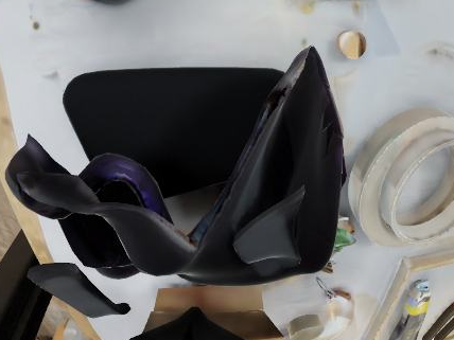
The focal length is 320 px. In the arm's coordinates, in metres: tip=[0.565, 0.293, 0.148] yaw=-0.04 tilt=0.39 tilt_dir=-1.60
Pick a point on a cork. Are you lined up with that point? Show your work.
Cork: pixel (351, 40)
Where the gripper would land: (197, 233)
Error right in the image ≈ 0.087 m
Error up in the image ≈ 0.144 m
Image right, in the arm's axes = (cos(yaw), sin(yaw)) = (cos(-0.04), sin(-0.04)) = (0.999, -0.040)
Image up, in the arm's axes = (-sin(yaw), cos(yaw)) = (0.040, 0.999)
Move = error right * image right + error up * image up = 0.087 * (0.999, -0.040) + 0.144 * (0.040, 0.999) = (0.093, 0.140) m
Goal = tip + move = (0.565, 0.293) + (0.093, 0.140) = (0.658, 0.433) m
Distance to move = sqrt(0.093^2 + 0.140^2) = 0.168 m
Lined up (within 0.02 m)? 0.168 >= 0.02, so no
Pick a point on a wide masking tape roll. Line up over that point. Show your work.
Wide masking tape roll: pixel (365, 210)
Where the gripper would land: (197, 233)
Error right in the image ≈ 0.114 m
Error up in the image ≈ 0.037 m
Image right, in the arm's axes = (cos(yaw), sin(yaw)) = (cos(-0.04), sin(-0.04)) = (0.999, -0.040)
Image up, in the arm's axes = (-sin(yaw), cos(yaw)) = (0.040, 0.999)
Move = error right * image right + error up * image up = 0.114 * (0.999, -0.040) + 0.037 * (0.040, 0.999) = (0.115, 0.032) m
Goal = tip + move = (0.565, 0.293) + (0.115, 0.032) = (0.680, 0.325) m
Distance to move = sqrt(0.115^2 + 0.032^2) = 0.119 m
Lined up before the move (within 0.02 m)? 0.119 >= 0.02, so no
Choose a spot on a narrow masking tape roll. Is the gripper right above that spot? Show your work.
Narrow masking tape roll: pixel (436, 225)
Where the gripper would land: (197, 233)
Error right in the image ≈ 0.181 m
Error up in the image ≈ 0.022 m
Image right, in the arm's axes = (cos(yaw), sin(yaw)) = (cos(-0.04), sin(-0.04)) = (0.999, -0.040)
Image up, in the arm's axes = (-sin(yaw), cos(yaw)) = (0.040, 0.999)
Move = error right * image right + error up * image up = 0.181 * (0.999, -0.040) + 0.022 * (0.040, 0.999) = (0.182, 0.015) m
Goal = tip + move = (0.565, 0.293) + (0.182, 0.015) = (0.747, 0.308) m
Distance to move = sqrt(0.182^2 + 0.015^2) = 0.183 m
Lined up (within 0.02 m)? 0.183 >= 0.02, so no
